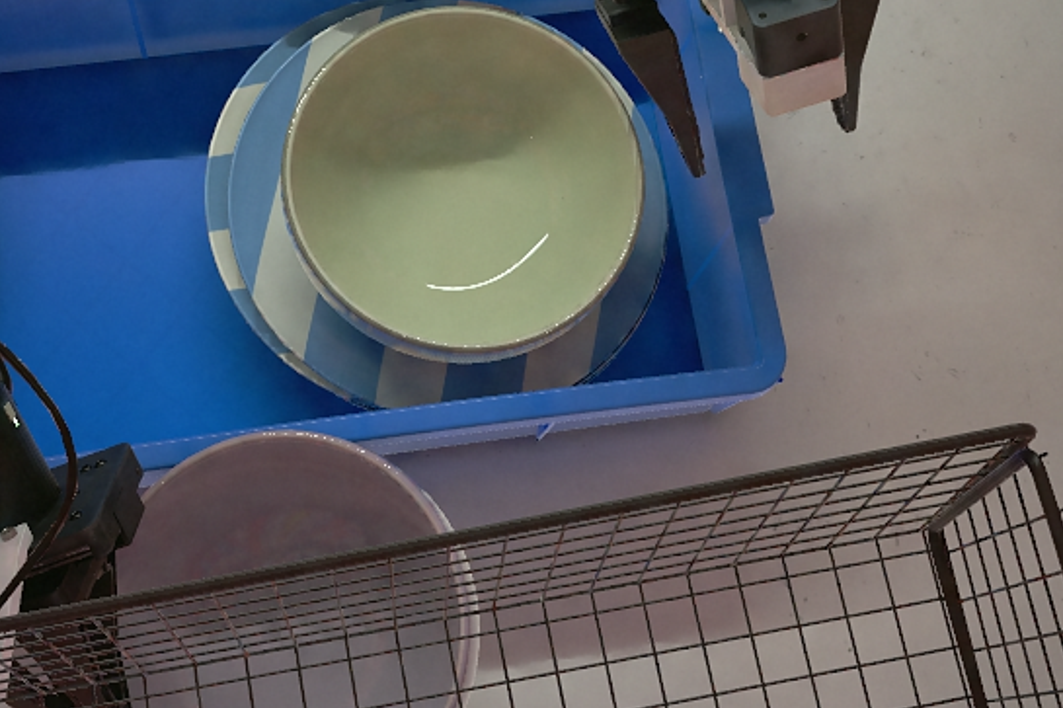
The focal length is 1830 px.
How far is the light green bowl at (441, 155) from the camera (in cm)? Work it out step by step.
Real span ~ 15.5 cm
Opposite edges: (280, 184), (645, 184)
Span in pixels = 645 - 280 = 365 px
Depth = focal length * real span / span in pixels = 1830 * 15.5 / 365 = 77.7 cm
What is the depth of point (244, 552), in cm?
75.8
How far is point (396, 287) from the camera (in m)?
0.812
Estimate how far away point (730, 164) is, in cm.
80.2
